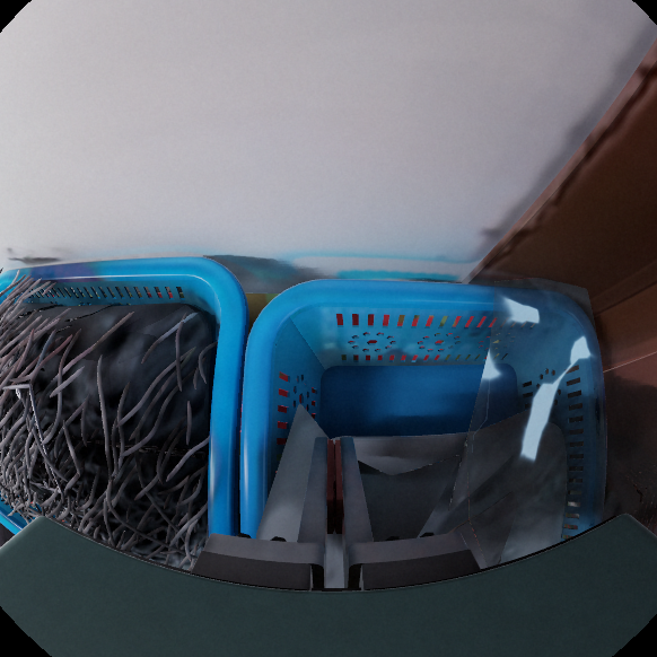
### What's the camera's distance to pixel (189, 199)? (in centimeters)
Estimated at 12.7 cm.

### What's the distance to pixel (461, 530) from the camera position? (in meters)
The camera is 0.135 m from pixel (461, 530).

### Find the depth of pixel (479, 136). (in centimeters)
8.8 cm or so.

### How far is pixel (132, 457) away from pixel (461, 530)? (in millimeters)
Estimated: 180 mm.

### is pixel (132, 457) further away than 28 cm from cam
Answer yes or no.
no

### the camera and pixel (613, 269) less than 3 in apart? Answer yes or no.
no

